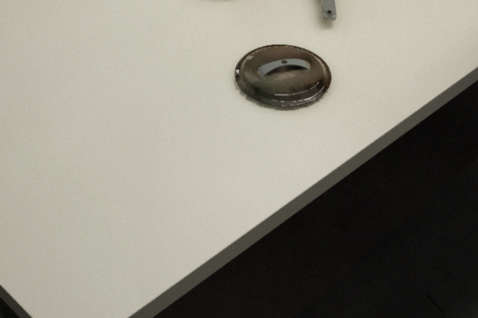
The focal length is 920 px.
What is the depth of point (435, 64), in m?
1.125
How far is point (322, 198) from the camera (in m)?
1.998
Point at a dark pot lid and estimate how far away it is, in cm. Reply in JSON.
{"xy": [275, 64], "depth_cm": 107.3}
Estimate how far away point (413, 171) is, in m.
2.073
